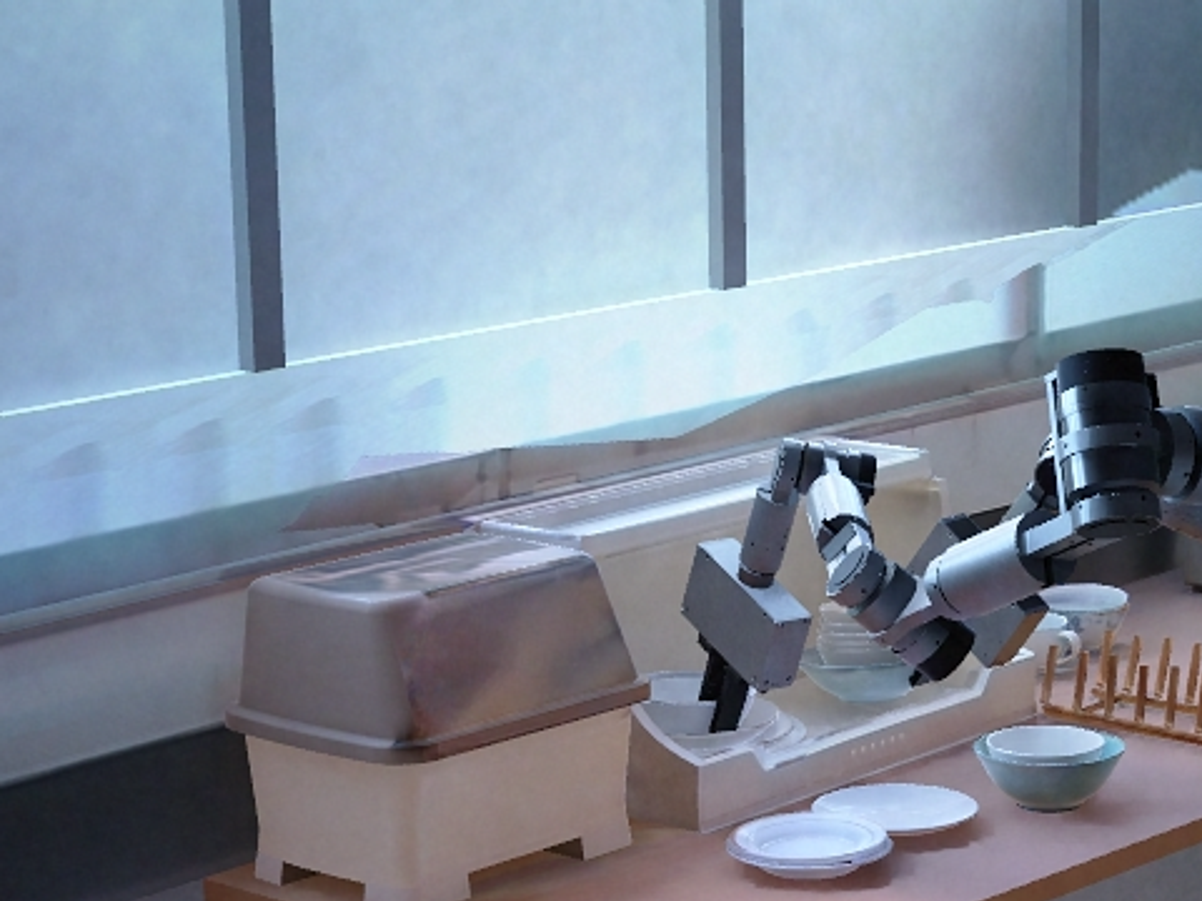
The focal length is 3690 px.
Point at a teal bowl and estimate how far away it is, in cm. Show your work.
Location: (1053, 792)
Edge pixels: (989, 774), (1111, 771)
Size in pixels = √((1111 - 989)² + (774 - 771)²) = 122 px
Actual size ≈ 11.9 cm
Depth = focal length × actual size / size in pixels = 3690 × 11.9 / 122 = 359.9 cm
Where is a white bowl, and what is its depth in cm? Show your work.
Location: (1025, 739)
Edge pixels: (986, 744), (1104, 744)
Size in pixels = 1104 - 986 = 118 px
Actual size ≈ 11.7 cm
Depth = focal length × actual size / size in pixels = 3690 × 11.7 / 118 = 365.9 cm
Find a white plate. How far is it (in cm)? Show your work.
Location: (847, 842)
Edge pixels: (729, 838), (885, 838)
Size in pixels = 885 - 729 = 156 px
Actual size ≈ 14.6 cm
Depth = focal length × actual size / size in pixels = 3690 × 14.6 / 156 = 345.3 cm
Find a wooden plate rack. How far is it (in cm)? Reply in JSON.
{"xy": [1138, 727], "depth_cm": 390.9}
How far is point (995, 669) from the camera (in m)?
3.937
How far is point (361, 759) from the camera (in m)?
3.262
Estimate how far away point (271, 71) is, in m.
3.421
